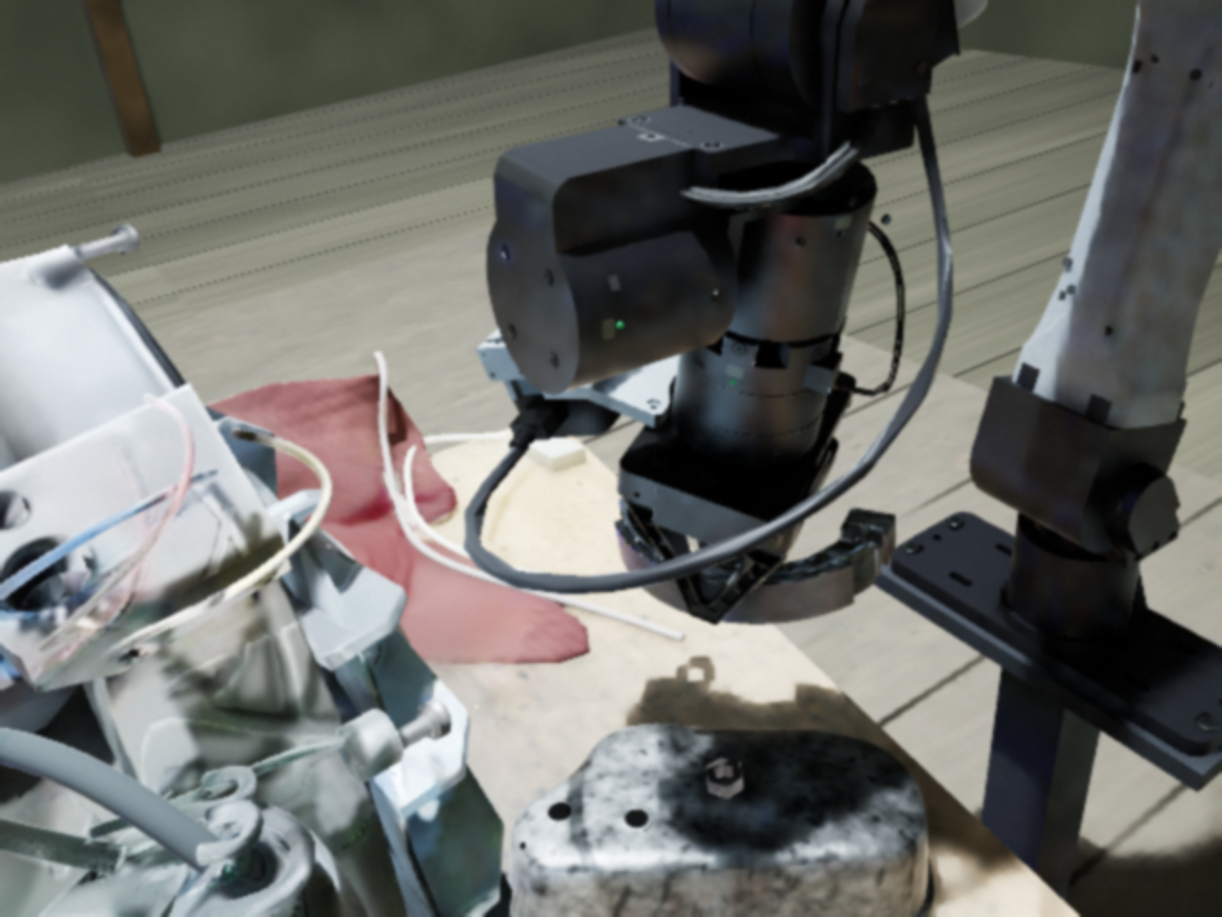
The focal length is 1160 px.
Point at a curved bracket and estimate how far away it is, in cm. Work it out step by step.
Location: (831, 568)
Edges: (765, 624), (895, 522)
Apparent span = sqrt((895 - 765)^2 + (624 - 522)^2) = 165 px
True span ≈ 7.4 cm
Distance from the camera = focal length * true span / apparent span = 1160 * 7.4 / 165 = 52.0 cm
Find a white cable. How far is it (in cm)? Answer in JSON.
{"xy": [382, 440], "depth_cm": 79.4}
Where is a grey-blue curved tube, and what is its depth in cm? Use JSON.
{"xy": [23, 755], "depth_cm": 18.1}
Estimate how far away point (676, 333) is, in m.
0.353
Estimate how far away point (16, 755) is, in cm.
18.1
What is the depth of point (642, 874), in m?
0.465
